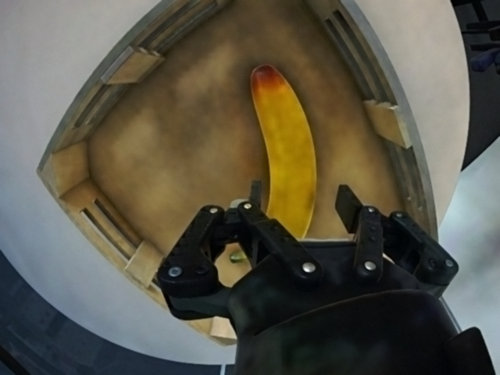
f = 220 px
**Do the fingers need to come up or go down in the wrist cam's view to aim at the surface at (324,105)? Use a full sentence.**
Pointing the TCP at the surface at (324,105) means moving it in the image up.

**What's the lateral misalignment of the surface at (372,183) relative to the jaws? Use a full sentence.**
The side offset from the fingertips to the surface at (372,183) works out to 7.4 centimeters to the right.

**How should the TCP move vertically in its camera image, up or down, to point straight at the surface at (108,275)? Use a full sentence.**
In the wrist camera image, pointing straight at the surface at (108,275) requires the gripper to move down.

**How far apart sideways are the gripper tips and the surface at (324,105), and in what direction? Use a full sentence.**
In the left-right direction, the surface at (324,105) is displaced from the claw by 1.9 centimeters to the right.

